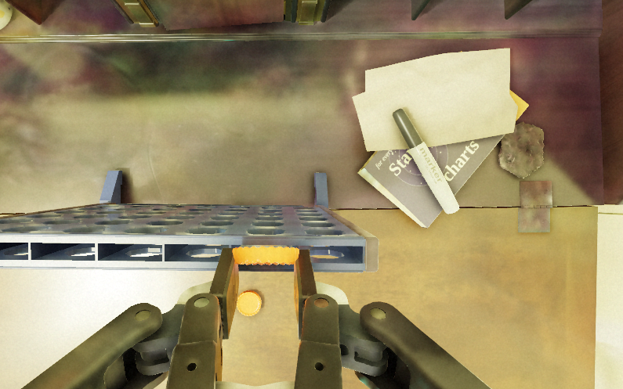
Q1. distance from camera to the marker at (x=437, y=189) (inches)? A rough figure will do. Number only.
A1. 15

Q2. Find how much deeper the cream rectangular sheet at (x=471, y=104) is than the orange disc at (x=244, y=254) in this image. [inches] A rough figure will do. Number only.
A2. 11

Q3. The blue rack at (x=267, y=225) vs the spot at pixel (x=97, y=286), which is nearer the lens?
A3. blue rack at (x=267, y=225)

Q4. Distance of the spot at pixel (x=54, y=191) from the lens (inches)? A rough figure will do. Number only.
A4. 15

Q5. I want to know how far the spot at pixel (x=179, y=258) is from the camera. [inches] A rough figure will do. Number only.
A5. 7

